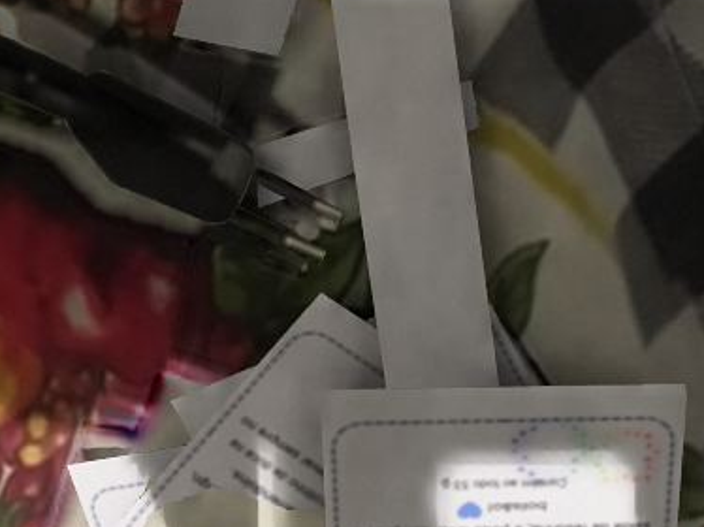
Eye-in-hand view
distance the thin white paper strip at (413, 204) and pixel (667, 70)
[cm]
About 4.7 cm.

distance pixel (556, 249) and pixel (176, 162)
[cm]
About 6.5 cm.

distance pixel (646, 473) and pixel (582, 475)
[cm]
About 1.1 cm.

